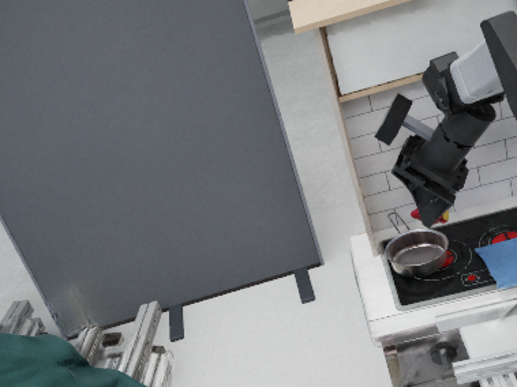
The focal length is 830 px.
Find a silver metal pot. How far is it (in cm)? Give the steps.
Position in the image: (416, 255)
Edges: (391, 240), (444, 263)
Size in pixels = √((444 − 391)² + (263 − 240)²) = 58 px
True size ≈ 9.8 cm
Distance = focal length × true size / size in pixels = 830 × 9.8 / 58 = 140.2 cm
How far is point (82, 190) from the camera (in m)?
2.156
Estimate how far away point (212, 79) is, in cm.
202.5
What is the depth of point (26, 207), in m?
2.170
